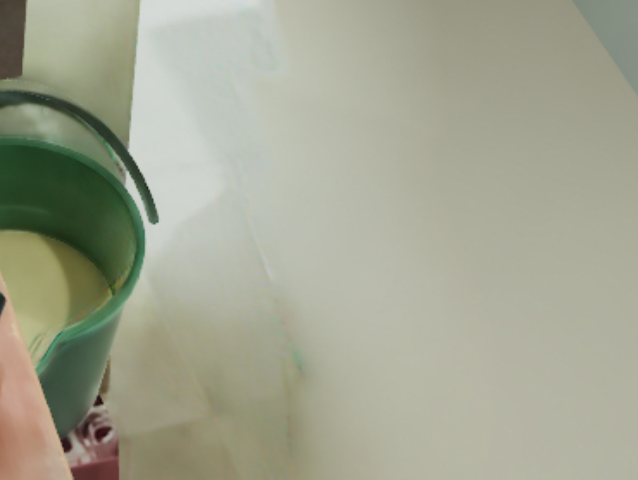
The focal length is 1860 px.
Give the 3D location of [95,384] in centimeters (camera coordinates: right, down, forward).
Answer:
(-24.8, 16.0, 207.3)

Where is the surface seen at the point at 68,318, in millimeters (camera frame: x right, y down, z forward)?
(-278, 87, 2065)

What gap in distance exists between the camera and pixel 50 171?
6.802ft

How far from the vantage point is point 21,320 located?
2.06 m

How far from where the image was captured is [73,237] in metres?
2.12

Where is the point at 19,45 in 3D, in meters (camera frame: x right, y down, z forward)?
(-0.159, -0.103, 0.987)

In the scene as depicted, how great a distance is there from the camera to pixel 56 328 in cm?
205.4

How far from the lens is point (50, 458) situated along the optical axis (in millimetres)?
1332

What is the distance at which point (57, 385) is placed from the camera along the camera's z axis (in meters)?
1.99

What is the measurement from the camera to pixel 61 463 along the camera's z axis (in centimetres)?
133.0

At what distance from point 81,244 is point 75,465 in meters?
0.25

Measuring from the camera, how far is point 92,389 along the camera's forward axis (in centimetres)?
207.2

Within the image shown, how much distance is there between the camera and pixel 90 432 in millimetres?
2120
